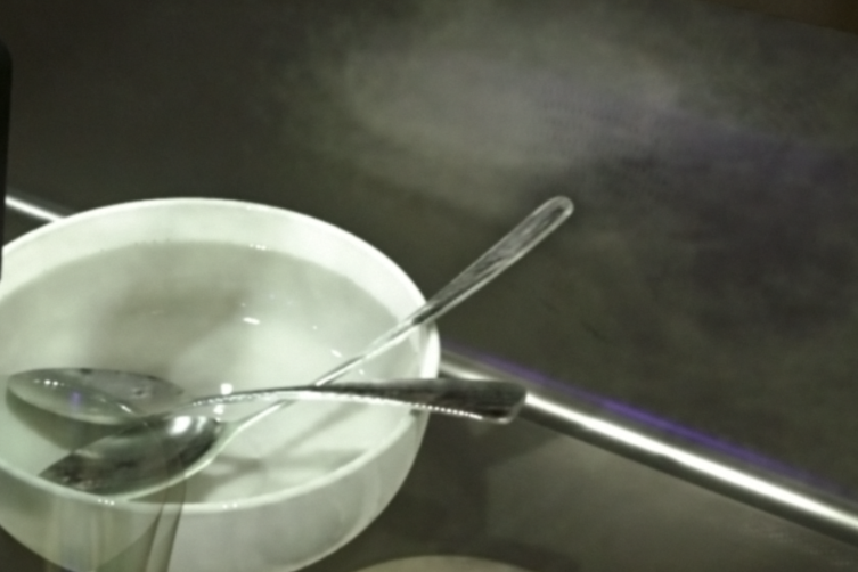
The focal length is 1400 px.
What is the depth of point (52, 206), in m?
0.621
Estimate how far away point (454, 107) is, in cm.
47.9
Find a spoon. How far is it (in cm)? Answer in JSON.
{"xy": [496, 402], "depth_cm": 40.7}
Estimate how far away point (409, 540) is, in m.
0.483
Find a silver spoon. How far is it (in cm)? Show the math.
Location: (521, 238)
Edge pixels: (338, 379), (570, 200)
Size in the image = √((570 - 338)² + (379 - 200)²) = 293 px
Actual size ≈ 9.3 cm
Depth = focal length × actual size / size in the image = 1400 × 9.3 / 293 = 44.4 cm
